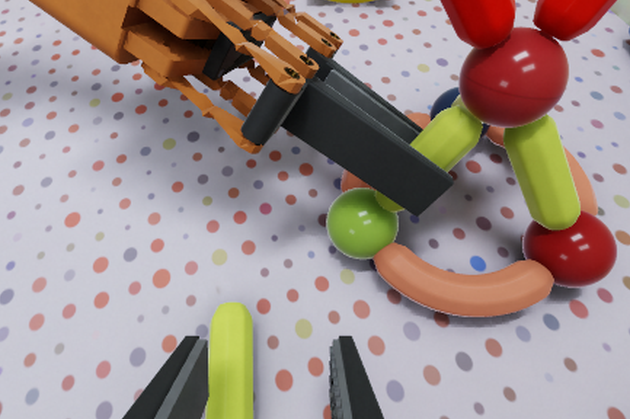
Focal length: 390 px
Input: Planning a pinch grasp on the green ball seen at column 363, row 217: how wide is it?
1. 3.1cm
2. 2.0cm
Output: 1.
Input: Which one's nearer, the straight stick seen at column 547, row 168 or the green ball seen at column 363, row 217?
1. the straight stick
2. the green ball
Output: 1.
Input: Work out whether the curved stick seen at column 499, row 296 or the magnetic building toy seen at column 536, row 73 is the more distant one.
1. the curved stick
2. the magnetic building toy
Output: 1.
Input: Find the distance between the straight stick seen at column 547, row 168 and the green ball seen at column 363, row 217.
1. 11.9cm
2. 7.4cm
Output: 2.
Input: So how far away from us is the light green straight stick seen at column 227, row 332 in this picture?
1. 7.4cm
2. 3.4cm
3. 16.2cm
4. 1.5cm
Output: 3.
